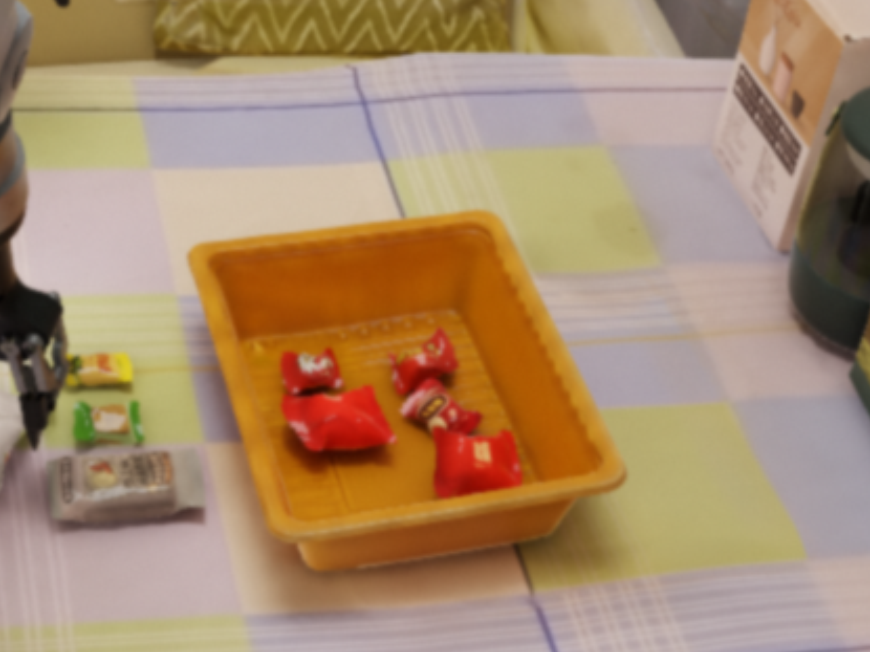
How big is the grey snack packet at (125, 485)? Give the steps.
True size ≈ 8.7 cm
Edge pixels: (48, 491), (203, 480)
Apparent size = √((203 − 48)² + (491 − 480)²) = 155 px
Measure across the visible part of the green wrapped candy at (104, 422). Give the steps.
True size ≈ 3.8 cm
Edge pixels: (75, 422), (140, 422)
Apparent size = 140 − 75 = 65 px
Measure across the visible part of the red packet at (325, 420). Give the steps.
True size ≈ 5.6 cm
Edge pixels: (291, 424), (383, 415)
Apparent size = √((383 − 291)² + (424 − 415)²) = 92 px
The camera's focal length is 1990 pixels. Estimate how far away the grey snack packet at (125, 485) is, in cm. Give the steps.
Distance from the camera = focal length × true size / apparent size = 1990 × 8.7 / 155 = 111.7 cm
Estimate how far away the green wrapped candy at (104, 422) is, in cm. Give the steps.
Distance from the camera = focal length × true size / apparent size = 1990 × 3.8 / 65 = 116.3 cm
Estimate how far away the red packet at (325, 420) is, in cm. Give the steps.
Distance from the camera = focal length × true size / apparent size = 1990 × 5.6 / 92 = 121.1 cm
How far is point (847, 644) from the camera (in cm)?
111.1
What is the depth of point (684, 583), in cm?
113.0
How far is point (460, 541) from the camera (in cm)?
112.3
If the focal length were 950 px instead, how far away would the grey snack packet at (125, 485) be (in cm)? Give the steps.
Distance from the camera = focal length × true size / apparent size = 950 × 8.7 / 155 = 53.3 cm
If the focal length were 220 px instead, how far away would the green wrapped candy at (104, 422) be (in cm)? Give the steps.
Distance from the camera = focal length × true size / apparent size = 220 × 3.8 / 65 = 12.9 cm
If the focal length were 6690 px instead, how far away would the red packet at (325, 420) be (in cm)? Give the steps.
Distance from the camera = focal length × true size / apparent size = 6690 × 5.6 / 92 = 407.2 cm
